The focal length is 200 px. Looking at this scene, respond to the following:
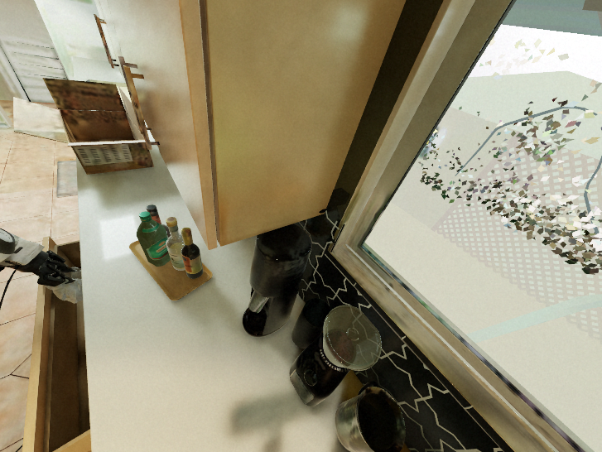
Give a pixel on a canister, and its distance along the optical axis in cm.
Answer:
(371, 429), 57.1 cm

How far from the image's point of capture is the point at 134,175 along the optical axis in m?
1.199

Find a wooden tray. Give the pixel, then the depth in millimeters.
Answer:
(177,285), 779 millimeters

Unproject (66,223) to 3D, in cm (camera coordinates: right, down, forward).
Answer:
(-217.5, -1.6, 194.0)

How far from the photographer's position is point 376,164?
1.433 ft

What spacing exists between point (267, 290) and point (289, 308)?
7.20 inches

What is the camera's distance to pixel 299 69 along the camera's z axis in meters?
0.285

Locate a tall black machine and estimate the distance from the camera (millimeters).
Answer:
(282, 269), 464 millimeters

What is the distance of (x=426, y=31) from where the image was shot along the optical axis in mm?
300

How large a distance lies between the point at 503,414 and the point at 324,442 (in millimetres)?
432

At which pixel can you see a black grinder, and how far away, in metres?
(353, 348), 0.496 metres

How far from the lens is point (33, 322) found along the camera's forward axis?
1.362 metres

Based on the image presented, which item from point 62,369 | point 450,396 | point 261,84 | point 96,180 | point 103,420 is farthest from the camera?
point 96,180

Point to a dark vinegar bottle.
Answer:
(190, 265)

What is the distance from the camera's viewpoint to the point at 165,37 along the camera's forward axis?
0.830ft

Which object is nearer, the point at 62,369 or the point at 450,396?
the point at 450,396

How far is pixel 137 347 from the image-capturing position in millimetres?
622

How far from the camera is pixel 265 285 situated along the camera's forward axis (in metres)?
0.507

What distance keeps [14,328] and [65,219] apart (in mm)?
1042

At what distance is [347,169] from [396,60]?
0.210 metres

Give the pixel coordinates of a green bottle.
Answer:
[152,247]

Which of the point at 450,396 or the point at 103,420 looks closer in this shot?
the point at 450,396

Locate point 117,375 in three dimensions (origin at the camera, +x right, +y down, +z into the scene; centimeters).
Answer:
(-50.1, 41.2, 56.9)
